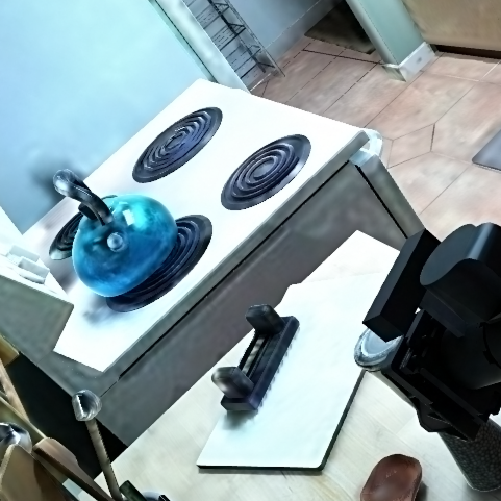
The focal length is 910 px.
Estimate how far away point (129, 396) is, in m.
1.443
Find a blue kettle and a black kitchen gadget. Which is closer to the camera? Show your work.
Blue kettle: at (114, 265), depth: about 148.5 cm
Black kitchen gadget: at (258, 360), depth: about 115.6 cm
Depths: 115.6 < 148.5
Closer to the camera: black kitchen gadget
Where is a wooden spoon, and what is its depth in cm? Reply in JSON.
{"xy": [385, 492], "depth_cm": 91.1}
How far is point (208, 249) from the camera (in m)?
1.498
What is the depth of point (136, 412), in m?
1.457
